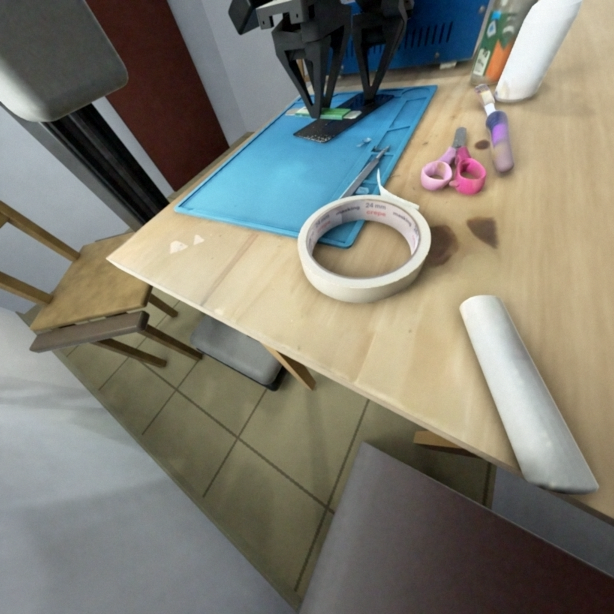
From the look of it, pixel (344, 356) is 14.1 cm from the camera.
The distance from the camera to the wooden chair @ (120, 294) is 67.6 cm.
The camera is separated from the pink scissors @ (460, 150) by 21.8 cm.
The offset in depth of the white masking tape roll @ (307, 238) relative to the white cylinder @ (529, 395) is 7.7 cm.
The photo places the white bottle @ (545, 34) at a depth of 21.9 cm.
